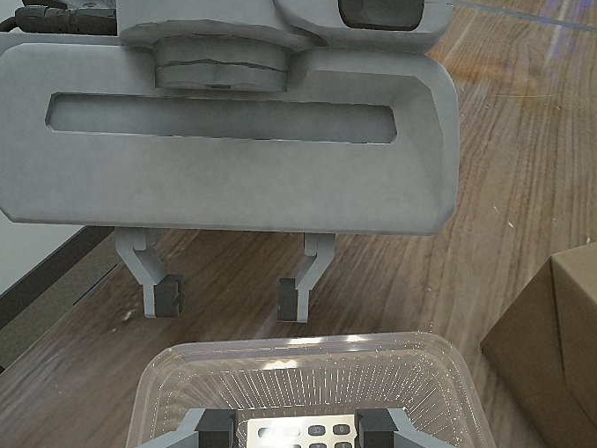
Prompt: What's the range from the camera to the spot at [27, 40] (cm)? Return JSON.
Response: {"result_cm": 17.0}

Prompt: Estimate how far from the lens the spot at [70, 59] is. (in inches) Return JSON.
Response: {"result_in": 6.2}

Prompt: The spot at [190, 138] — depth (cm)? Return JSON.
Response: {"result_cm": 16.4}

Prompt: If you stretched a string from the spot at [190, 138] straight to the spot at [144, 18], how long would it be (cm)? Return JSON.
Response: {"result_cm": 4.5}

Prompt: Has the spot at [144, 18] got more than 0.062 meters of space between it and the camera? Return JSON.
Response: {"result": true}

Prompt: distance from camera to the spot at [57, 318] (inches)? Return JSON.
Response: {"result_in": 46.7}

